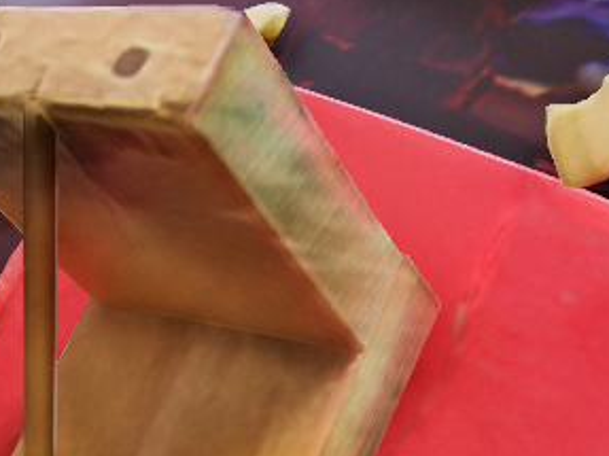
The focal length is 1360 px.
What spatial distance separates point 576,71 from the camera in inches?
10.58

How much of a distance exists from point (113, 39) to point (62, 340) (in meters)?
0.096

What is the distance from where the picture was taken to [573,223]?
0.242m

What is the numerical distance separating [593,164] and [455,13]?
0.060m

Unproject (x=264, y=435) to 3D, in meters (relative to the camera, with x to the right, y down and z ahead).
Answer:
(-0.007, 0.034, 0.221)

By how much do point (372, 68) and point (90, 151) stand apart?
10.9cm

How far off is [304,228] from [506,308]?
5.0 centimetres

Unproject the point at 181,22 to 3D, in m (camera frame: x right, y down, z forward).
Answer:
(-0.017, -0.028, 0.188)

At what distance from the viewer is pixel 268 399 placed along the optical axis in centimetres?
22.4

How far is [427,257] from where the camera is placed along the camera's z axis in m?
0.250

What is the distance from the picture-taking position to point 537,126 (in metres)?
0.265

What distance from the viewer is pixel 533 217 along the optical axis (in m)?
0.246

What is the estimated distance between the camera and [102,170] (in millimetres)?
201

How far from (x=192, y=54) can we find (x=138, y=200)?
3.0 cm

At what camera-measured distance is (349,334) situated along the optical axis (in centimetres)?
21.8

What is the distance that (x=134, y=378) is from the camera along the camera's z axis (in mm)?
239

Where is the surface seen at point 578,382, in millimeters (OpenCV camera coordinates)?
(45, 25, 221)
